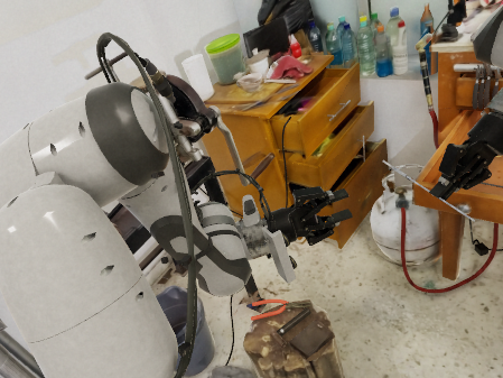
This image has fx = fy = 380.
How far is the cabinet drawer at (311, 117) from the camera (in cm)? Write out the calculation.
Actual size ≈ 48.5 cm
Edges: (276, 149), (359, 75)
Apparent size = √((359 − 276)² + (149 − 75)²) = 111 px
Depth = focal length × actual size / apparent size = 380 × 48.5 / 111 = 166.0 cm
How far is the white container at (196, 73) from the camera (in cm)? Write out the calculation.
Actual size ≈ 20.8 cm
Edges: (191, 56), (205, 98)
Apparent size = √((205 − 191)² + (98 − 56)²) = 44 px
Depth = focal length × actual size / apparent size = 380 × 20.8 / 44 = 179.6 cm
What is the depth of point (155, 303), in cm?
33.5
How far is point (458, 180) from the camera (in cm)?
76.6
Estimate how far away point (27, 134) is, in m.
0.358
